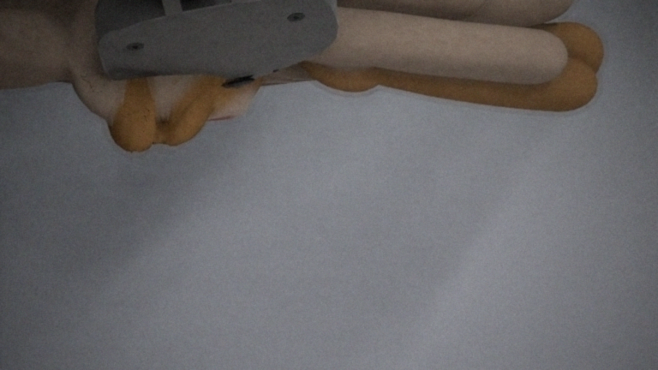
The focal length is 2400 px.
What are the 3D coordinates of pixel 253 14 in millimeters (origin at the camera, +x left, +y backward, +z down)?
(18, -575, -41)

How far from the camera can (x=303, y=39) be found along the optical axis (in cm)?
59.3

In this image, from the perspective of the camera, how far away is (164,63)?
23.38 inches

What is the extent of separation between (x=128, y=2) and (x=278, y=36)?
39mm

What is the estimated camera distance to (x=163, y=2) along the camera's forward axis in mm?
567

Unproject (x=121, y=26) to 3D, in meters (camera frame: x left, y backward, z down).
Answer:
(0.050, -0.572, -0.038)

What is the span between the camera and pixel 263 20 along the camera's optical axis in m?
0.579

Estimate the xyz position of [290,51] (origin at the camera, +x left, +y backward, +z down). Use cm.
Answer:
(1.0, -59.9, -3.3)

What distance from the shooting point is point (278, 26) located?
0.584m

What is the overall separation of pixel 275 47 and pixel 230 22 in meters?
0.021

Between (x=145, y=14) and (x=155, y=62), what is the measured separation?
0.93 inches

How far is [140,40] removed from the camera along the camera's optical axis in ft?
1.899

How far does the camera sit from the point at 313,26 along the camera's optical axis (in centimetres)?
58.7

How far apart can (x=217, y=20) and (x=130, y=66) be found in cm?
3.0

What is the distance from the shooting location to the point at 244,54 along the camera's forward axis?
59.6cm

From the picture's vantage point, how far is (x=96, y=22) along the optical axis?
22.97 inches
